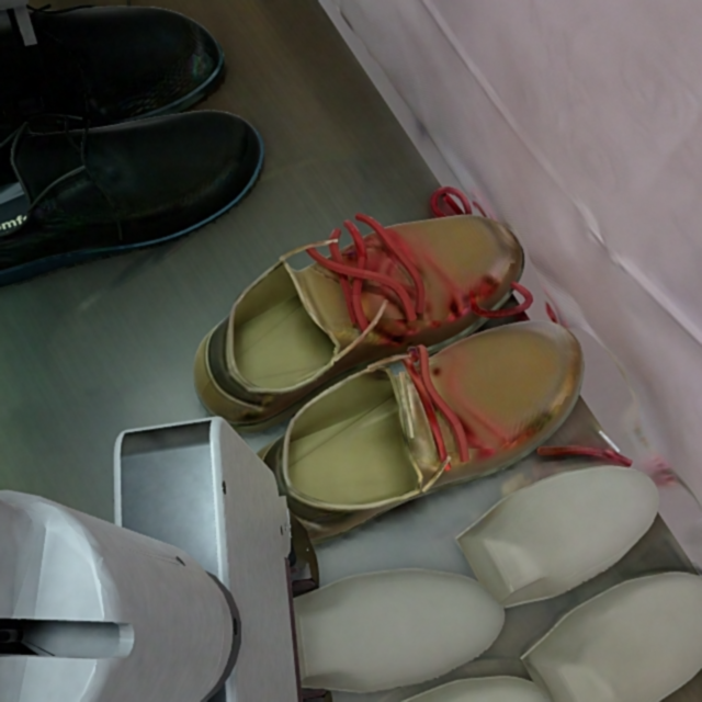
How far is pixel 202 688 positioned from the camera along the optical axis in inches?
8.17

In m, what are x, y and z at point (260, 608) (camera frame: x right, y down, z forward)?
(-0.036, 0.103, 0.308)

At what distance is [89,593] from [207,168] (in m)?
0.504

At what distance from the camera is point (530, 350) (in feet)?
1.802

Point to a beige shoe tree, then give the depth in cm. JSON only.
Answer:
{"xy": [429, 638], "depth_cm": 50.9}

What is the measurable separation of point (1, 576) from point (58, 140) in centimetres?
49.6

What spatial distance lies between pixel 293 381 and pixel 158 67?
0.924ft

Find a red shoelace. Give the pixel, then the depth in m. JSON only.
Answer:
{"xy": [360, 312], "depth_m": 0.506}

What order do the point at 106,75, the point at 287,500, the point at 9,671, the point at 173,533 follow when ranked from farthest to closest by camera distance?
the point at 106,75
the point at 287,500
the point at 173,533
the point at 9,671

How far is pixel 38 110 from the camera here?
572mm

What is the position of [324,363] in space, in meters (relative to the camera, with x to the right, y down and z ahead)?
(-0.020, 0.009, 0.577)

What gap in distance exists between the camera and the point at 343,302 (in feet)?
1.693

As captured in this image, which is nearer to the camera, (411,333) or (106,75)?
(411,333)

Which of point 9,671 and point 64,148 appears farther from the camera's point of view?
point 64,148

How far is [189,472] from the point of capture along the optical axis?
276 millimetres

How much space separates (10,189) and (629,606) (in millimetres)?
562

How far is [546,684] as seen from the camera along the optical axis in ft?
1.696

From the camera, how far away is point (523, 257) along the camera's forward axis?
1.997 feet

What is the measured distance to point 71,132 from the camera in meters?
0.578
